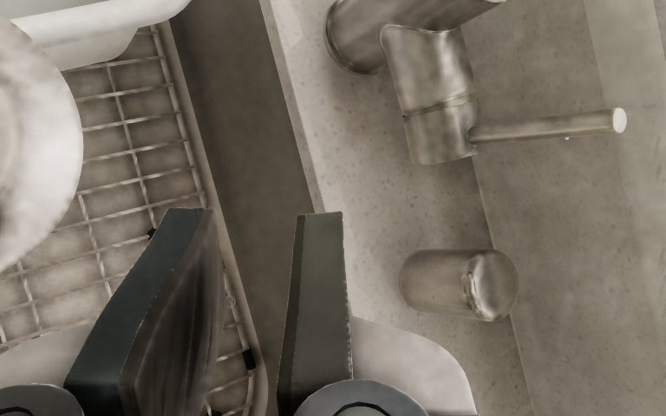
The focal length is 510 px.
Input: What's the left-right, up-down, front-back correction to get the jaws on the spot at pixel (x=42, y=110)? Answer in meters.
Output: left by 0.038m, up by 0.021m, forward by 0.015m
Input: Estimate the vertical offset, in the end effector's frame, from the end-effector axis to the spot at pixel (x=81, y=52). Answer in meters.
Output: down by 0.031m
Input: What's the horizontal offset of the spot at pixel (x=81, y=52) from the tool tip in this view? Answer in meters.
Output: left by 0.180m
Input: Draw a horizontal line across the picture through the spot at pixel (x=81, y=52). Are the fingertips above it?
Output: no
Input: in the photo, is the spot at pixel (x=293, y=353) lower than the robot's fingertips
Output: yes
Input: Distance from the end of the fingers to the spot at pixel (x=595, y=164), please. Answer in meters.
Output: 0.262m
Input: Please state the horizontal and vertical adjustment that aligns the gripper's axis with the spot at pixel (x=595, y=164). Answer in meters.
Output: right by 0.161m, down by 0.067m
